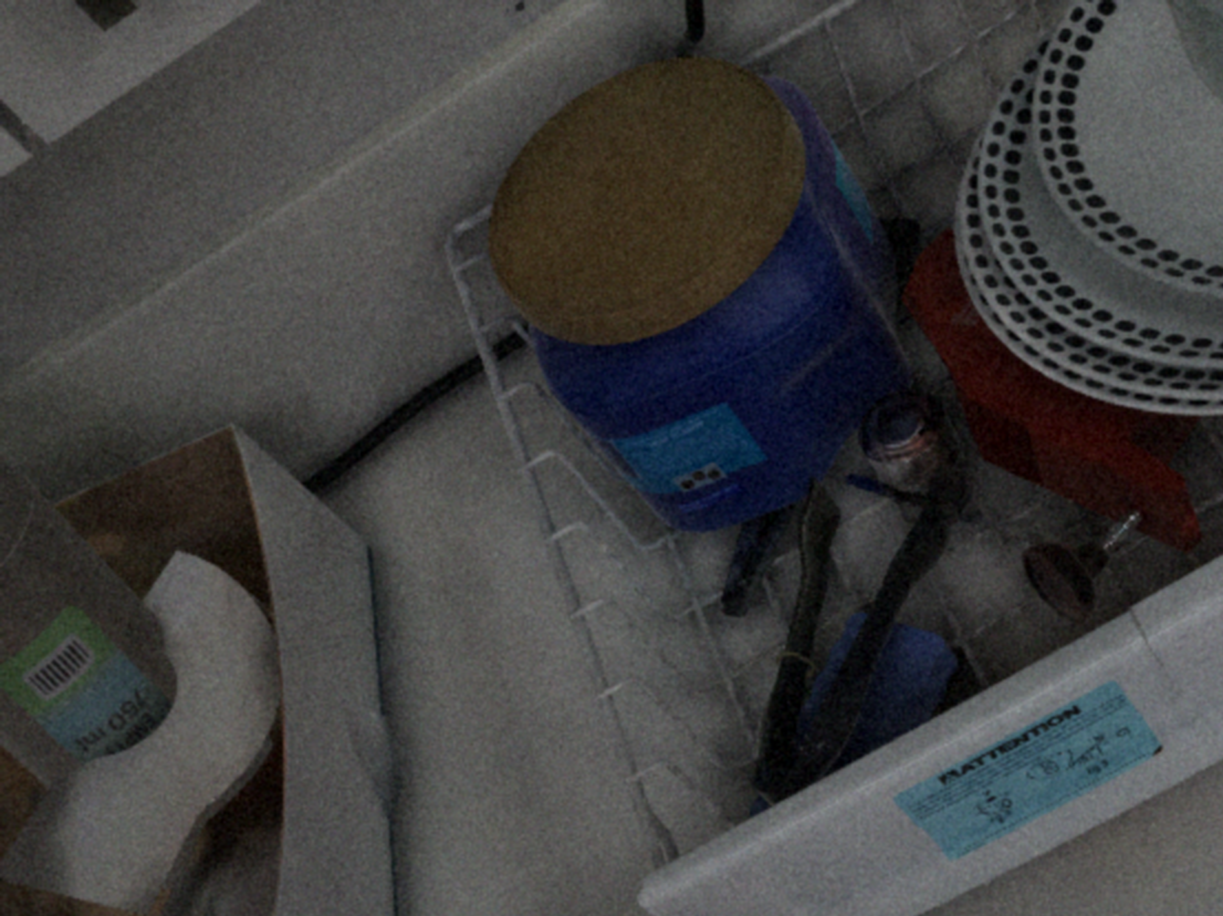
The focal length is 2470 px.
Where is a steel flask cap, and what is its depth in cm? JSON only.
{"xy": [921, 436], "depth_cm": 111.5}
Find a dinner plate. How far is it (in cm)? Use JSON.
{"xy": [1204, 408], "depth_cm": 100.2}
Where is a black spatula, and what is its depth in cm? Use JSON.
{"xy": [759, 540], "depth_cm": 115.6}
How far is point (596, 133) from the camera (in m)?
1.12
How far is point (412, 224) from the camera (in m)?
1.22
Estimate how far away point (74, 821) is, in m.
1.10
